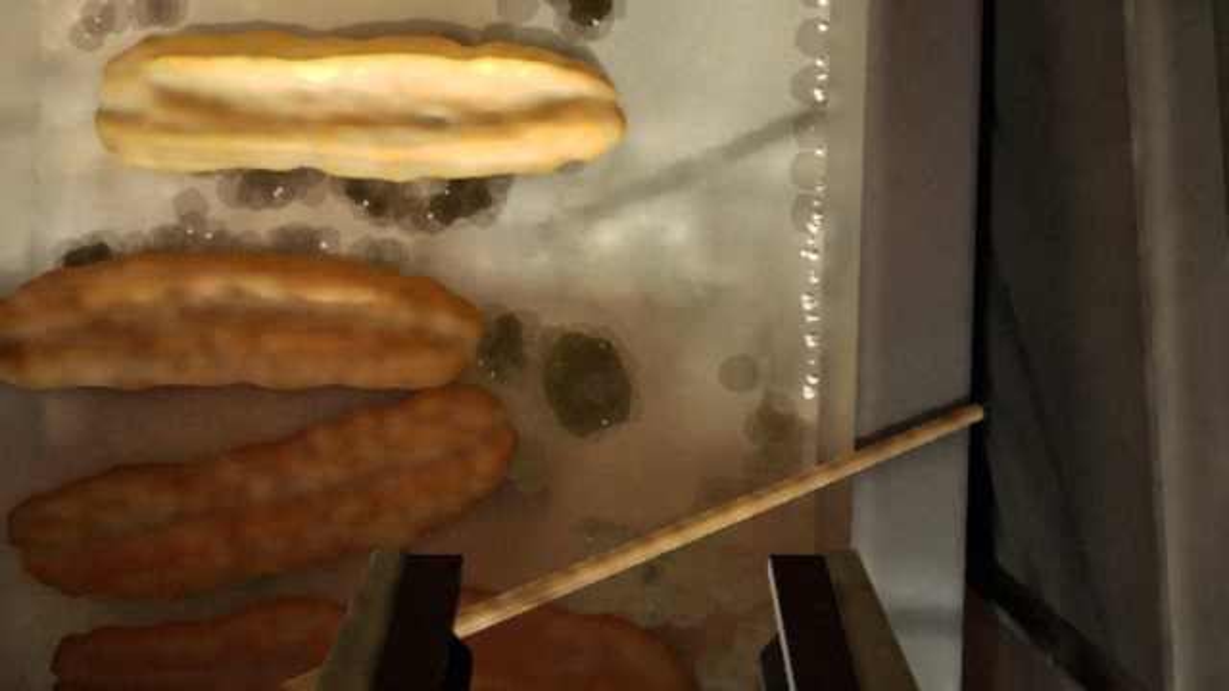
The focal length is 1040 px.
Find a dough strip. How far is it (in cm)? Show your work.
Pixel: (202, 333)
Opposite edges: (241, 249), (241, 381)
Span in pixels = 381 − 249 = 132 px
True span ≈ 6.8 cm
Distance = focal length × true span / span in pixels = 1040 × 6.8 / 132 = 53.6 cm
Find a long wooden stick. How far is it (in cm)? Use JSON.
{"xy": [650, 548], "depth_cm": 37.0}
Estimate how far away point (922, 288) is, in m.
0.367
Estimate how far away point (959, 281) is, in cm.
36.6
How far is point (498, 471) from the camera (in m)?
0.524
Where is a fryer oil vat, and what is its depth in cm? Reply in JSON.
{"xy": [899, 68], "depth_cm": 36.7}
